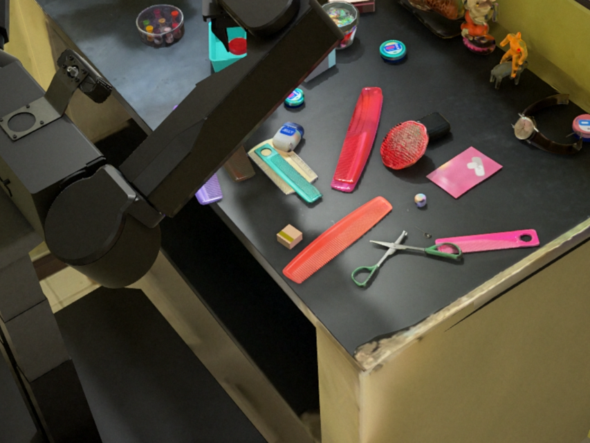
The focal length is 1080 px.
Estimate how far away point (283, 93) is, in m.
1.40
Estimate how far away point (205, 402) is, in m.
2.11
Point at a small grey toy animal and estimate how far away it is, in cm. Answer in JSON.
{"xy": [501, 70], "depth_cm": 174.4}
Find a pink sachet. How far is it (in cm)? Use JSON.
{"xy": [458, 176], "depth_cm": 165.0}
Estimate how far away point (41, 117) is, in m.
1.50
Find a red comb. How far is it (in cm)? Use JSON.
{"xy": [367, 128], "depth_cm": 172.4}
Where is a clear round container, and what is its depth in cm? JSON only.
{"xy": [157, 41], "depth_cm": 190.5}
